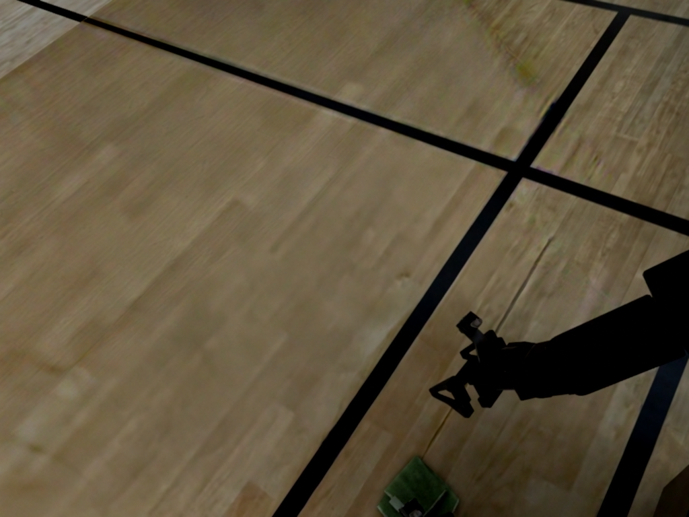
[request] distance camera the point at (206, 23)
A. 2.03 m B. 3.32 m
[reply] A
[request] distance camera the point at (566, 106)
A. 0.97 m B. 1.55 m
[reply] B
[request] distance camera the point at (381, 503)
A. 0.27 m B. 1.01 m C. 0.14 m D. 0.52 m
[reply] B
[request] distance camera the point at (155, 333)
A. 2.72 m B. 1.29 m
[reply] B
